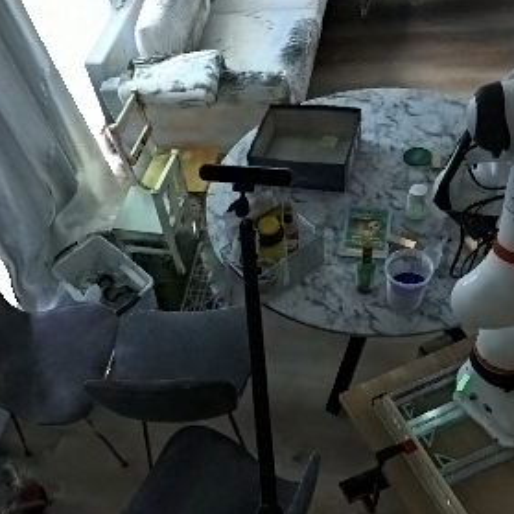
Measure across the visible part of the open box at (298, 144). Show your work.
True span: about 33.3 cm
Opposite edges: (252, 140), (357, 150)
Span in pixels = sqrt((357 - 252)^2 + (150 - 140)^2) = 105 px
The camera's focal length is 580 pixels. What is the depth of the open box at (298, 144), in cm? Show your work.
Depth = focal length * true span / span in pixels = 580 * 33.3 / 105 = 183.9 cm
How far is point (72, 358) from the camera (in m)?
1.963
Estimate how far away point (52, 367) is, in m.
1.964
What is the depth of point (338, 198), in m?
1.786
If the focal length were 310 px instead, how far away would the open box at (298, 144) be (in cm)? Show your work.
Depth = focal length * true span / span in pixels = 310 * 33.3 / 105 = 98.3 cm
